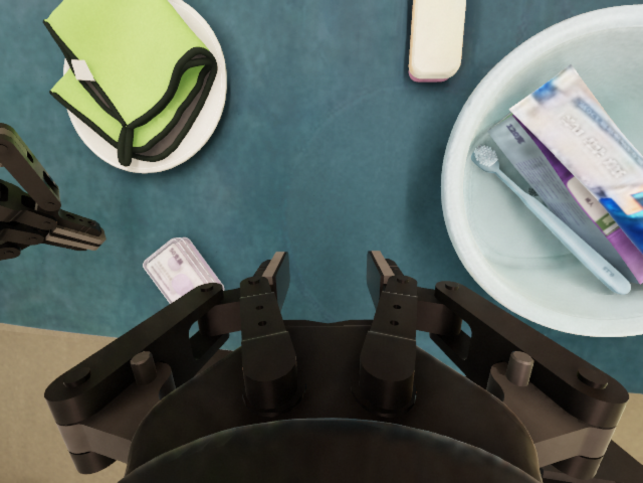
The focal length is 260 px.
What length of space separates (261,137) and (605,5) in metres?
0.388

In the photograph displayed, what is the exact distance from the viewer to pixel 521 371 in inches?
2.66

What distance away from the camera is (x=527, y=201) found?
0.261 metres

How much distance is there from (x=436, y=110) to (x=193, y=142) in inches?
11.08

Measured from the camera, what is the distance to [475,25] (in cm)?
28.3

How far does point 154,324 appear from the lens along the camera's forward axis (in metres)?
0.085

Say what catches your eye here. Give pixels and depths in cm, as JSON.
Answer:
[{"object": "light blue toothbrush", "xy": [479, 157], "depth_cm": 27.7}, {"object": "white plate", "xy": [199, 133], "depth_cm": 30.5}, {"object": "green folded cloth", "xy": [163, 79], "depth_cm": 28.9}]

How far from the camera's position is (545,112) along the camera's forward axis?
0.203 m

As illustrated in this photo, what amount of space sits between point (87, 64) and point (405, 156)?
381mm

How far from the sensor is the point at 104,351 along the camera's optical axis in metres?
0.073

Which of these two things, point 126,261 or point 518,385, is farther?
point 126,261

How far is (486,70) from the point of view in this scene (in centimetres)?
28.6

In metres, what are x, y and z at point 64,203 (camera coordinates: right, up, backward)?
(-0.341, 0.050, -0.347)

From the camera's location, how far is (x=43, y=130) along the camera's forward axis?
34.2 centimetres

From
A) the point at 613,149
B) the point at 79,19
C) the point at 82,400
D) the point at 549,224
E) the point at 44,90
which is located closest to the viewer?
the point at 82,400

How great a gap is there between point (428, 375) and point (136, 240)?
38.7 centimetres

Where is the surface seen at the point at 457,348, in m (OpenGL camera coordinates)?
(0.052, -0.041, -0.100)
